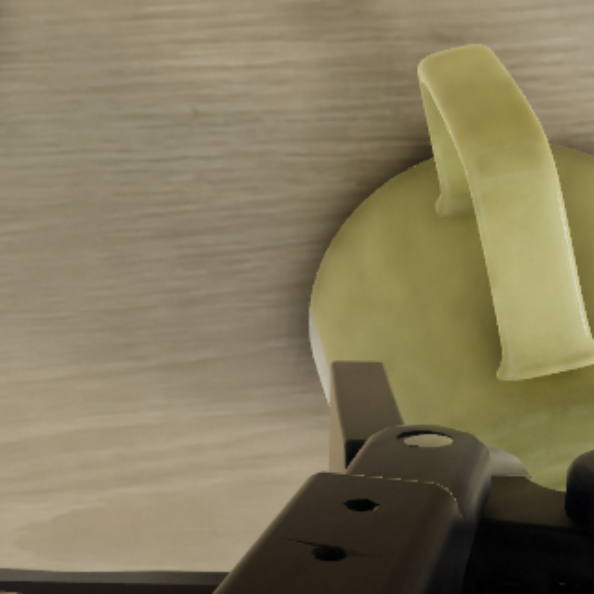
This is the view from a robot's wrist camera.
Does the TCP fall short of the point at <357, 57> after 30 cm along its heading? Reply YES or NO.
NO
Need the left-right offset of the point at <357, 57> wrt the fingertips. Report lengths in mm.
Looks like 38 mm to the right.
